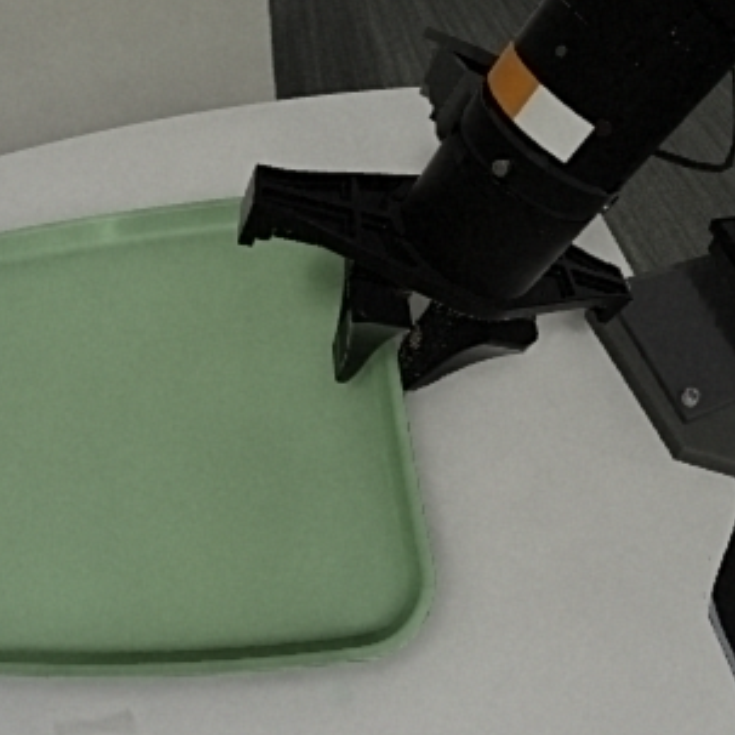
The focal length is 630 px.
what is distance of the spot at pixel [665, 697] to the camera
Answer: 217 mm
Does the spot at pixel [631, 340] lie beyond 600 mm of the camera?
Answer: No
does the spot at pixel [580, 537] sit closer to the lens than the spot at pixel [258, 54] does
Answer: Yes
